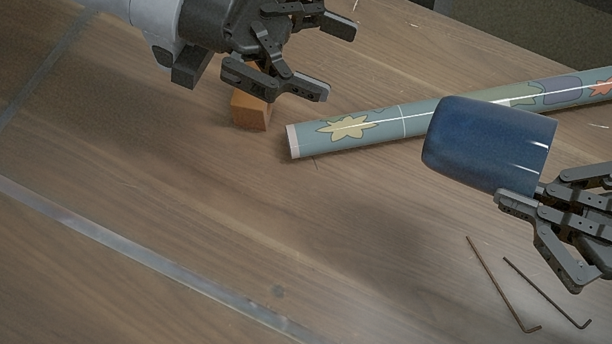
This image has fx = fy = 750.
(1) What's the range from the camera to the spot at <32, 35>? In mm, please.
Solution: 1019
(2) What's the range from the camera to the blue wrapping paper roll at <584, 84>? In mm, please.
Solution: 916
(3) What's the range from the camera to the dark blue mug at <510, 160>? In mm, please.
Solution: 641
